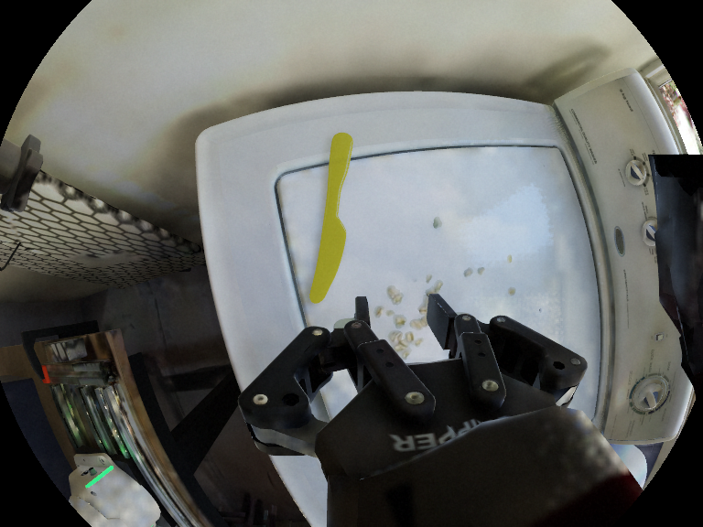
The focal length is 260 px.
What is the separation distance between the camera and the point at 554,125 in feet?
0.94

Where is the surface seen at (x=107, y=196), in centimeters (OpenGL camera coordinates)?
(-47.4, 13.1, -32.2)

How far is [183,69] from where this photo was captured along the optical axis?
7.00 inches

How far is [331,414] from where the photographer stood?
22.1 centimetres

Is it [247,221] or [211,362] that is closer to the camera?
[247,221]

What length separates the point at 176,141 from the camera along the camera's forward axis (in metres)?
0.29

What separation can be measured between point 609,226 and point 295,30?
50.7 centimetres

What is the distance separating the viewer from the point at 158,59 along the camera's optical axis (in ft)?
0.49

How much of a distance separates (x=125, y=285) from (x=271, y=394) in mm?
866

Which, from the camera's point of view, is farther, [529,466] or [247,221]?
[247,221]

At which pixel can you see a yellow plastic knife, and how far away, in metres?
(339, 167), 0.234 metres

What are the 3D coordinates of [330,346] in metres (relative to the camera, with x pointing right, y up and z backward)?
(-0.009, -0.038, -0.112)

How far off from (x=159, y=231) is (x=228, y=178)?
1.015ft

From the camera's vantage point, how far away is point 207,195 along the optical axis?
0.22m

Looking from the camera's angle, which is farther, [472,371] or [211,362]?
[211,362]

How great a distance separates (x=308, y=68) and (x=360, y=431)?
0.35 metres

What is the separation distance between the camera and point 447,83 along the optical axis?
1.055 ft

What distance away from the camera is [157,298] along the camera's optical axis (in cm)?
103.9
